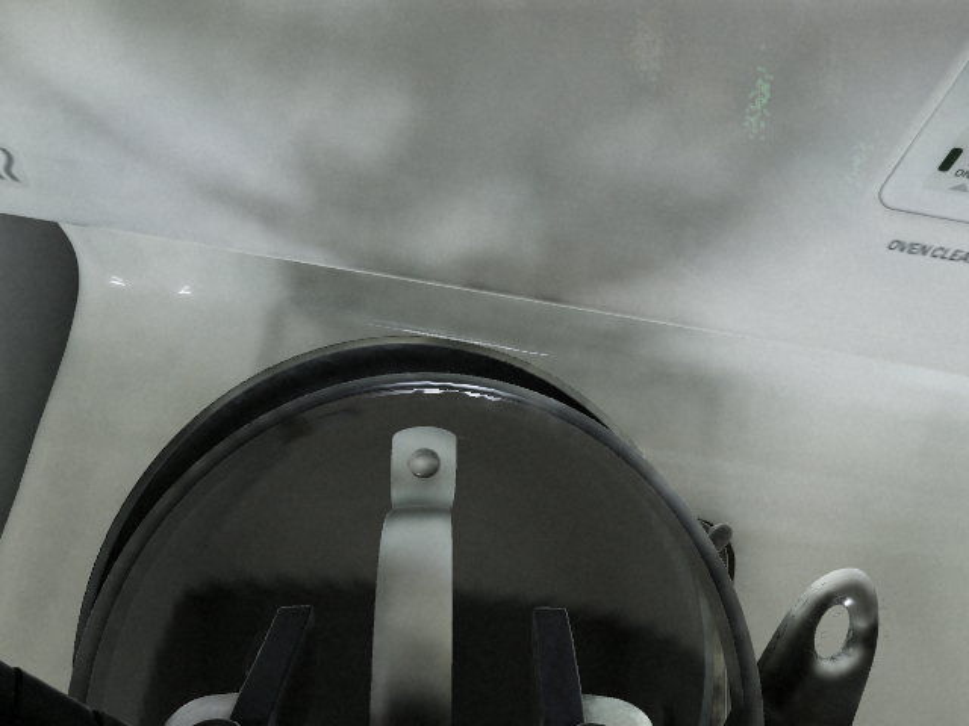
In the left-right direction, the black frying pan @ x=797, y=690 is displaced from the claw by 10.0 cm to the right.
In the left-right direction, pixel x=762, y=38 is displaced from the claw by 6.7 cm to the right.
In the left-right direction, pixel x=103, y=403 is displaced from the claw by 14.4 cm to the left.
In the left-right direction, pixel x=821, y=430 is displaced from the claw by 16.4 cm to the right.
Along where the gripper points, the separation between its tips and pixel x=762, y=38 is 1.4 cm.
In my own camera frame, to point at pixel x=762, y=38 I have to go up.
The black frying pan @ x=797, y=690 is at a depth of 21.9 cm.
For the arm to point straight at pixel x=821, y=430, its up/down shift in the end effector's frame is 2.0 cm down.
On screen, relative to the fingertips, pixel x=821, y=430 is higher.
